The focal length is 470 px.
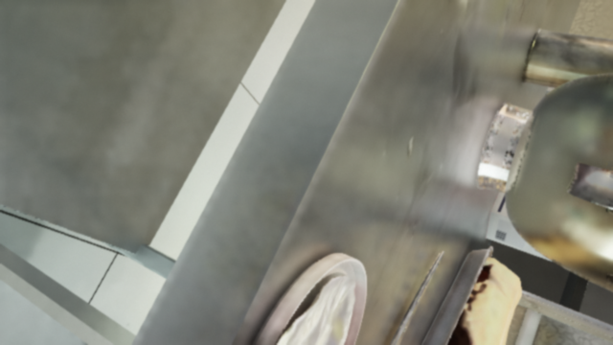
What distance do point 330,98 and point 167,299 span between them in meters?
0.101

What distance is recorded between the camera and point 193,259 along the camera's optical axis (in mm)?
183

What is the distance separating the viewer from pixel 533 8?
0.483m

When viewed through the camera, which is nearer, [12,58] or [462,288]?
[462,288]

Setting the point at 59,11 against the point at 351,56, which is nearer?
the point at 351,56

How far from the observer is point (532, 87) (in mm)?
678

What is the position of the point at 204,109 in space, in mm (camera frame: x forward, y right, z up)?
(1037, -224, 138)

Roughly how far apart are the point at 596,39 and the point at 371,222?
42.6 cm

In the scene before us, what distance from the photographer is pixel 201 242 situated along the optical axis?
0.605ft

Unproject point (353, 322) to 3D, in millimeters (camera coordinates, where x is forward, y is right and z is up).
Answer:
(260, 26, -83)

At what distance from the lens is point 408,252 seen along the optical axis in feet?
1.120

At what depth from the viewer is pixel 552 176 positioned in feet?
1.337

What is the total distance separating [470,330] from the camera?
1.791 ft

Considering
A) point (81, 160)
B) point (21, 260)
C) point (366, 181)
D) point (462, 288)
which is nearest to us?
point (366, 181)

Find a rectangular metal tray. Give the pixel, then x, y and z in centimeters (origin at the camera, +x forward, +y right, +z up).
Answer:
(454, 308), at (54.0, 16.9, -15.5)

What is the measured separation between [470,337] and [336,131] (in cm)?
44.5

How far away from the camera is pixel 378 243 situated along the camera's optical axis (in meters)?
0.274

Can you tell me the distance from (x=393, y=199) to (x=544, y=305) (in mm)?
1358
